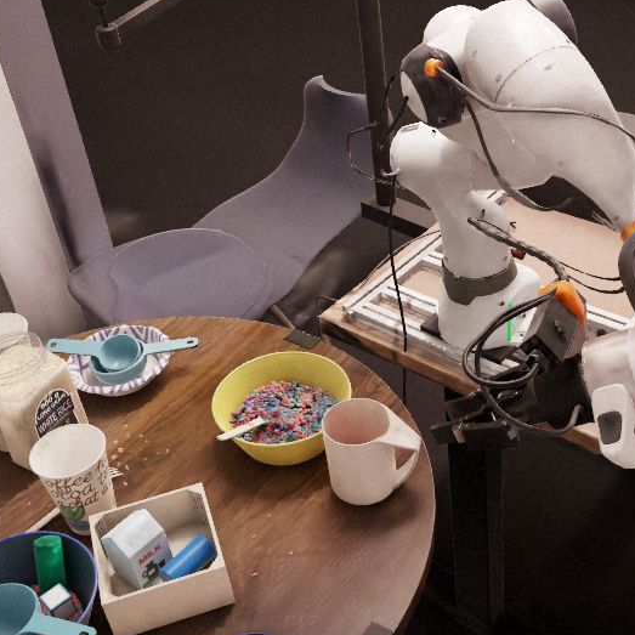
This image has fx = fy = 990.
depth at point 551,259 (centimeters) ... 101
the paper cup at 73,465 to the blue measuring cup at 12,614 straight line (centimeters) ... 20
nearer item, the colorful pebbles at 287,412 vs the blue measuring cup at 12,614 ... blue measuring cup
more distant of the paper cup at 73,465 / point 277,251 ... point 277,251
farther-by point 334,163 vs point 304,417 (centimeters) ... 163
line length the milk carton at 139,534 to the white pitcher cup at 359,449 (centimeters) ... 26
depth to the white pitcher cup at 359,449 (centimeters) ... 109
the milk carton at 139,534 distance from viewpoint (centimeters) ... 107
